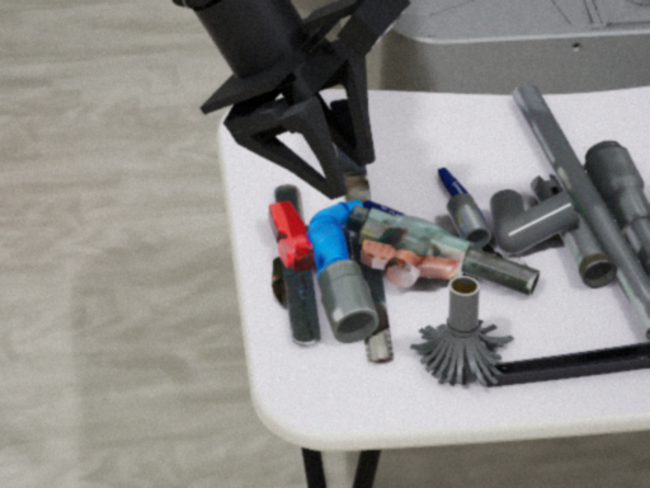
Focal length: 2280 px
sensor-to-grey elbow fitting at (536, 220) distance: 1.71 meters
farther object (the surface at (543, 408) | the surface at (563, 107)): the surface at (563, 107)
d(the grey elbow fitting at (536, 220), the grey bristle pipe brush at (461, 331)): 0.14 meters
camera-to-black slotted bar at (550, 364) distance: 1.63 meters
